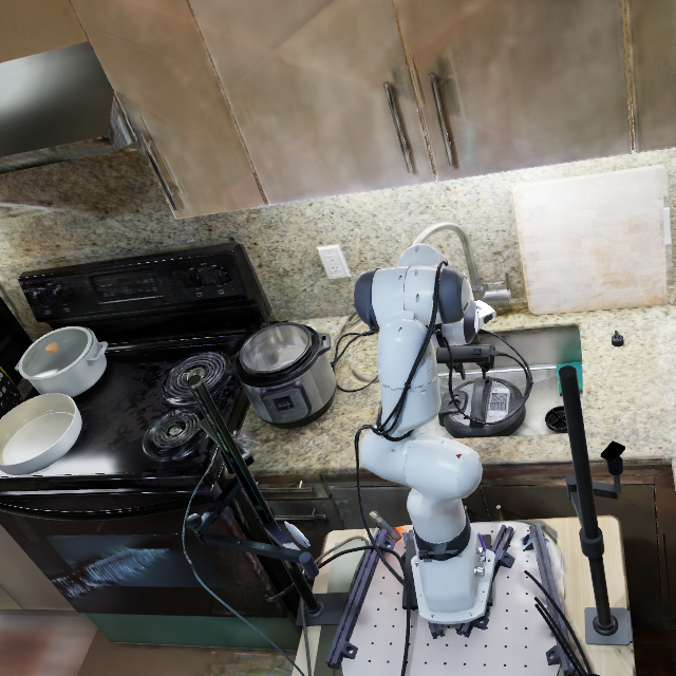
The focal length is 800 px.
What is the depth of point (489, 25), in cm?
151.9
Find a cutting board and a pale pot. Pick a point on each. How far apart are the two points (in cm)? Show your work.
Cutting board: pixel (565, 238), depth ≈ 208.6 cm
Pale pot: pixel (81, 376), depth ≈ 239.8 cm
Difference across the image ≈ 140.4 cm
Depth difference = 239.8 − 208.6 = 31.2 cm
Total distance = √(difference across the image² + depth difference²) = √(140.4² + 31.2²) = 143.8 cm
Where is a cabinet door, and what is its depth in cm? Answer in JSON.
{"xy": [192, 155], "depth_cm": 185.4}
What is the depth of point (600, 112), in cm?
158.5
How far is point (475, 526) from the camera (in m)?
1.858
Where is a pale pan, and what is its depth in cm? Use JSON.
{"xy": [53, 426], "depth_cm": 235.9}
